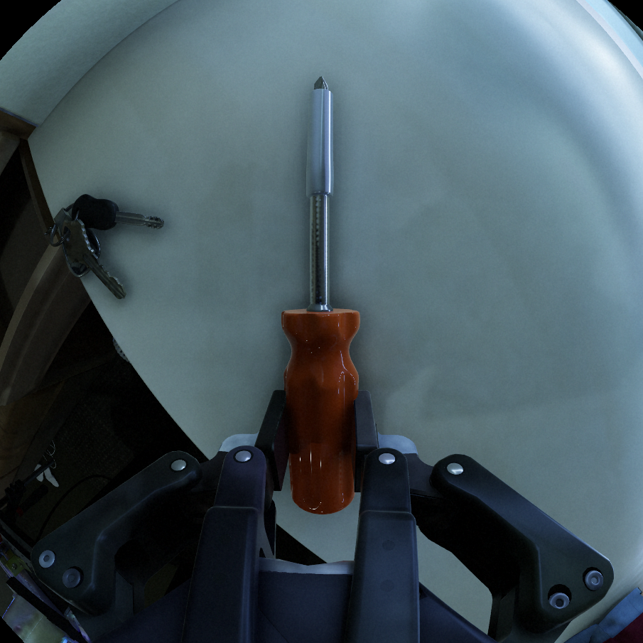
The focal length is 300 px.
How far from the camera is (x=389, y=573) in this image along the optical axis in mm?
38

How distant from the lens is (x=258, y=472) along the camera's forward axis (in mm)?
70

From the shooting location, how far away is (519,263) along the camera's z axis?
12.3 centimetres

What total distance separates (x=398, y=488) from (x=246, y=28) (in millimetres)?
227

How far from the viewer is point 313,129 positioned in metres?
0.099

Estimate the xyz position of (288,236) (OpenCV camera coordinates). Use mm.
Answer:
(-14, -37, 125)

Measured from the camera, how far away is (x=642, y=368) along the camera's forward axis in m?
0.125

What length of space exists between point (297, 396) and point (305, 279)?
5.0 cm

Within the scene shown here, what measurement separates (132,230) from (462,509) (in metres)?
0.181

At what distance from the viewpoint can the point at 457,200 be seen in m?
0.121

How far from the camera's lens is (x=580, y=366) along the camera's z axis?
0.127 m

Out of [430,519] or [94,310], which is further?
[94,310]

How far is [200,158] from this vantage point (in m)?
0.122

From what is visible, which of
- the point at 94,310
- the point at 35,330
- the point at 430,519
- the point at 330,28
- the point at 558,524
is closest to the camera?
the point at 558,524

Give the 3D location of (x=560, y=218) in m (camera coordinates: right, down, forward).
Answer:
(0.127, -0.058, 0.119)

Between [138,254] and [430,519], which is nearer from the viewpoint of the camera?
[430,519]

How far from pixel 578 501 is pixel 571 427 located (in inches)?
3.30
